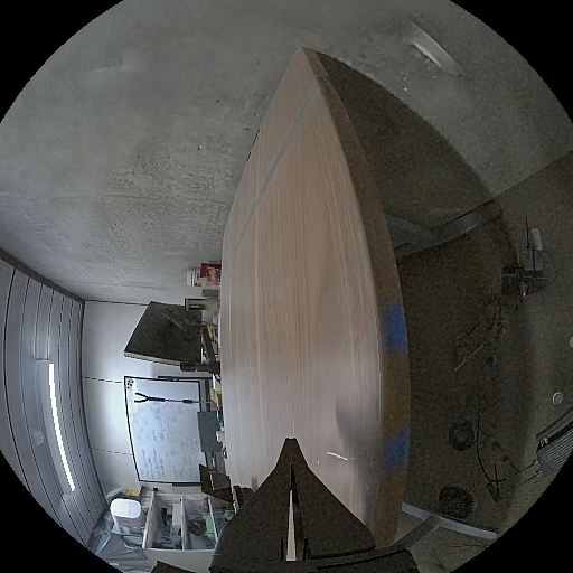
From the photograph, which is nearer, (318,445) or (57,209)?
(318,445)

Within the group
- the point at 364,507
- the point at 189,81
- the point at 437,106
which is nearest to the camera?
the point at 364,507

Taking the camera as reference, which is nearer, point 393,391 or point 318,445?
point 393,391

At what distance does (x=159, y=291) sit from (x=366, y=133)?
1860 mm

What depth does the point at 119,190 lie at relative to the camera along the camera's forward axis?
0.550 meters

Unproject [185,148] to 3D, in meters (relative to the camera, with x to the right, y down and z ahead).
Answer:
(-0.255, -0.347, 0.459)

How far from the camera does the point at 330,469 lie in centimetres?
12.0

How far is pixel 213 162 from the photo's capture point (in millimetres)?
525

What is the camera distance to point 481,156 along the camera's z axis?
1.384 feet

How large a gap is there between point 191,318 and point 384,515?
1.391m

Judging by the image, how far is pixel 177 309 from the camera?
4.372 ft

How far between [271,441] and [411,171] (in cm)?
74.0

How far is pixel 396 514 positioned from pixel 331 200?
0.217m

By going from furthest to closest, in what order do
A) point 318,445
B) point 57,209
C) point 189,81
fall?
1. point 57,209
2. point 189,81
3. point 318,445

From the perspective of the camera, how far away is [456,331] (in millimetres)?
762

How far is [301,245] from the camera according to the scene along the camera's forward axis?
0.629 feet

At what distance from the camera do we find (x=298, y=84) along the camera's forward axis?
0.225 metres

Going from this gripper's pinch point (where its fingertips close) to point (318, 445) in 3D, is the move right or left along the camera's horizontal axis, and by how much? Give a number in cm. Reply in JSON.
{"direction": "right", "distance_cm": 2.1}

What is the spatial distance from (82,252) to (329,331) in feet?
4.584

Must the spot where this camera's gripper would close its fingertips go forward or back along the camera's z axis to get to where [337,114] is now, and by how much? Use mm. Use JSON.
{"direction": "forward", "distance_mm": 48}

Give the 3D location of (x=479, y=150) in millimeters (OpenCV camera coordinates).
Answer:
(563, -397, 405)

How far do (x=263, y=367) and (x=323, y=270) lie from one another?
171mm

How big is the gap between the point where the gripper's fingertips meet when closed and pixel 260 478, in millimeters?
271

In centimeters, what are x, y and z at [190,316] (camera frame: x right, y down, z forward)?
(-59.9, 18.6, 132.8)

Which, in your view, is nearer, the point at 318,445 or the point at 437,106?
the point at 318,445

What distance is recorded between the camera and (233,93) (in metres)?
0.333

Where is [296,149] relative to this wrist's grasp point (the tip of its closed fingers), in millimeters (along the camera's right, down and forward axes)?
(8, -242, 108)
